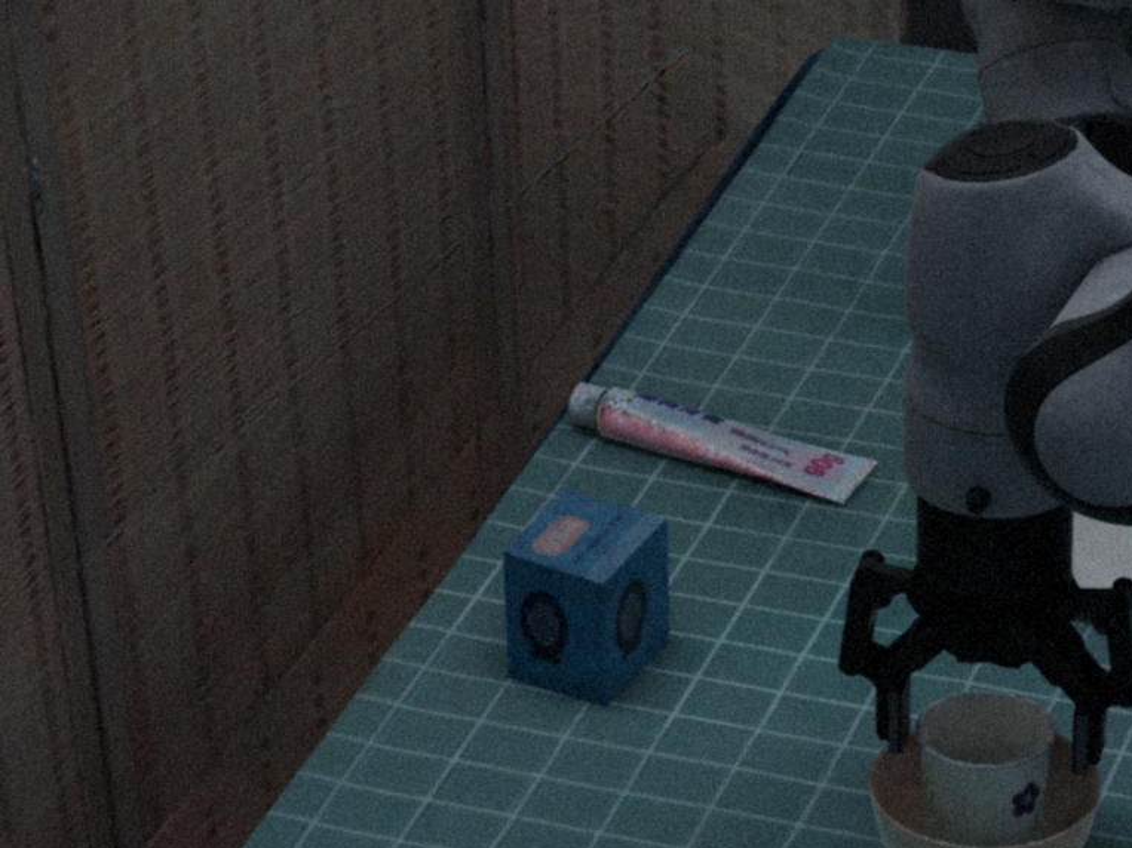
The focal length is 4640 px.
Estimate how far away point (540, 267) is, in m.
3.213
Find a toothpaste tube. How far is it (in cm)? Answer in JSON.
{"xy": [708, 438], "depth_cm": 268.4}
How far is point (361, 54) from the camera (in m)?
2.966
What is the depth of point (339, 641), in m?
3.123
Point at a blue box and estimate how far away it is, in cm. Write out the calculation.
Location: (595, 581)
Edge pixels: (586, 495), (586, 701)
Apparent size = 701 - 495 = 206 px
Actual size ≈ 11.3 cm
Distance from the camera = focal length × actual size / apparent size = 4640 × 11.3 / 206 = 254.5 cm
